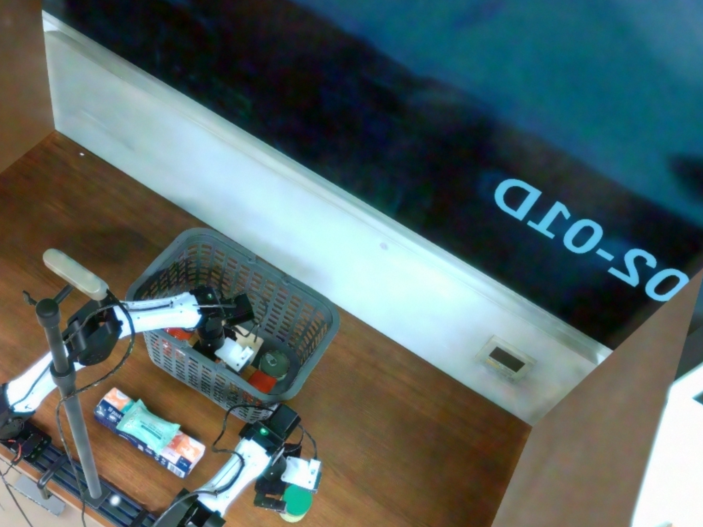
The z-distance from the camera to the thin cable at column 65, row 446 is 1.27 m.
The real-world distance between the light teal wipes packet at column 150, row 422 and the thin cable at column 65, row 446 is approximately 0.34 m.
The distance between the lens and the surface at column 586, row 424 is 1.48 m.
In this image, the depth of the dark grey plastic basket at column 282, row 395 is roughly 1.52 m.
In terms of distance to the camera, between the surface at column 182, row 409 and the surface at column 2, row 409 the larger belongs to the surface at column 182, row 409.
